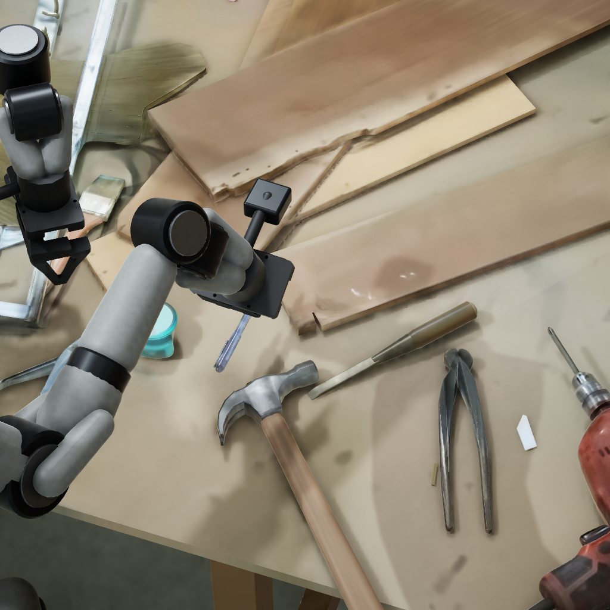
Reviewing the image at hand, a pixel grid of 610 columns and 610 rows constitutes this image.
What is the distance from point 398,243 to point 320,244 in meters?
0.092

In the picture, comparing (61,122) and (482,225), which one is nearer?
(61,122)

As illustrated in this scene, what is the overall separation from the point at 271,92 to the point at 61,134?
0.427 metres

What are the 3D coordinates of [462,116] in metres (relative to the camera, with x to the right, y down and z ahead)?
(0.197, -0.235, 2.458)

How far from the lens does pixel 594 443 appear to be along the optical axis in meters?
2.098

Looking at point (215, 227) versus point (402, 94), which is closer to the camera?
point (215, 227)

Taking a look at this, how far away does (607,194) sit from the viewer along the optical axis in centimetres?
237.5

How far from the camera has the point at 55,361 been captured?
2.236 m

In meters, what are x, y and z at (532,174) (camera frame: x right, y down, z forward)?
(0.277, -0.158, 2.395)

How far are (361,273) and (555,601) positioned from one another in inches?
19.02

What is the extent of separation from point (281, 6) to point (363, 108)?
8.79 inches

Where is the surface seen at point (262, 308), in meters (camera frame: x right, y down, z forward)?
(-0.046, 0.004, 2.123)

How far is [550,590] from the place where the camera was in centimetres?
202.1

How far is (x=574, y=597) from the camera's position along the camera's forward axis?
6.602 ft

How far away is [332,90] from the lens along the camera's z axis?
2462 mm

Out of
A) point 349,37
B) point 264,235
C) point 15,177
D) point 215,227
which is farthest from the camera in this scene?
point 349,37

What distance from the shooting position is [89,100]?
2447 millimetres

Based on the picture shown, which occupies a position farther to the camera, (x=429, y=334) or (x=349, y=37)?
(x=349, y=37)

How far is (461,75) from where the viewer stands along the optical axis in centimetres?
247.5

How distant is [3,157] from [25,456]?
630 mm

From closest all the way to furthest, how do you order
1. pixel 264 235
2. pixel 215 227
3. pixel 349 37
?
pixel 215 227
pixel 264 235
pixel 349 37

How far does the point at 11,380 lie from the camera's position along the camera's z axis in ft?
7.279

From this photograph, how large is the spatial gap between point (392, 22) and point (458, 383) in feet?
1.834
